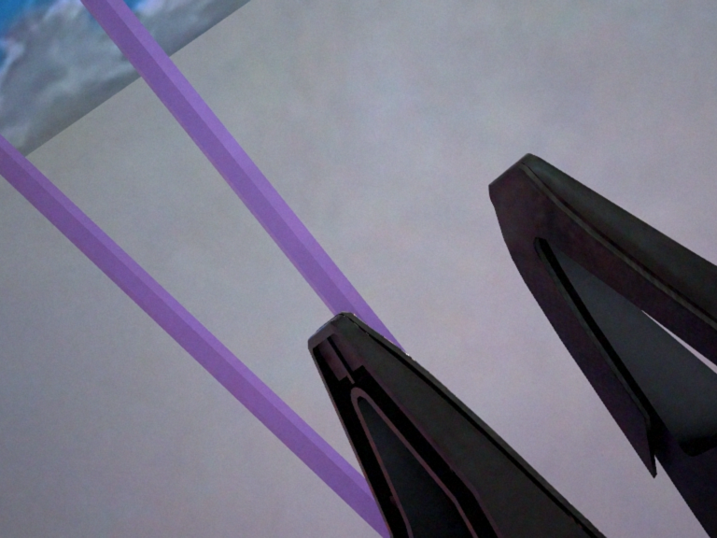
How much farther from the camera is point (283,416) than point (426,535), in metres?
0.085 m
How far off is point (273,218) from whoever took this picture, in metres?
0.465 m
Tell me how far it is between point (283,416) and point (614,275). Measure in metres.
0.105 m
